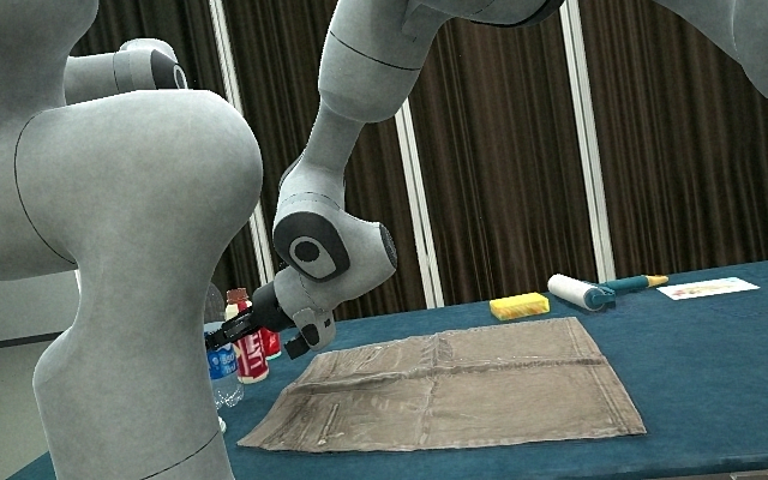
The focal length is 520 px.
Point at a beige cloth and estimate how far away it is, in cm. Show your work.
Pixel: (557, 369)
Edges: (276, 399), (616, 375)
Size in the image = sqrt((616 - 276)**2 + (399 - 375)**2) = 341 px
True size ~ 49.5 cm
Depth = focal length * true size / size in the image = 520 * 49.5 / 341 = 75.5 cm
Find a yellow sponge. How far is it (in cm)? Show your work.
Pixel: (537, 300)
Edges: (491, 311), (548, 301)
Size in the image = sqrt((548 - 491)**2 + (311 - 301)**2) = 58 px
True size ~ 11.5 cm
Depth = focal length * true size / size in the image = 520 * 11.5 / 58 = 103.1 cm
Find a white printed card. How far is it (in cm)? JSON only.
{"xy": [725, 286], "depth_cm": 98.2}
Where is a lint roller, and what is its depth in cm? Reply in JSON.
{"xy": [581, 289], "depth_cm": 99.7}
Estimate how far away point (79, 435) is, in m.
0.33
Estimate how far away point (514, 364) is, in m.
0.78
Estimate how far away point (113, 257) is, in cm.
31.3
